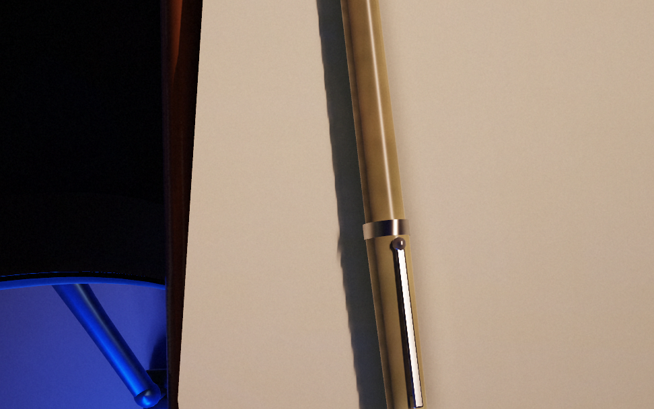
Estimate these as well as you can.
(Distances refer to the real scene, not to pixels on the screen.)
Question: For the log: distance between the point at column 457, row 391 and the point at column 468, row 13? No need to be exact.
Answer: 10 cm

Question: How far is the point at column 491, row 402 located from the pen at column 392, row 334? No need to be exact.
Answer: 3 cm

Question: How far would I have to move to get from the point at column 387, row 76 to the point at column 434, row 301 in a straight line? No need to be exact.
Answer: 6 cm

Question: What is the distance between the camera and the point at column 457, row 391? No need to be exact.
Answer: 20 cm

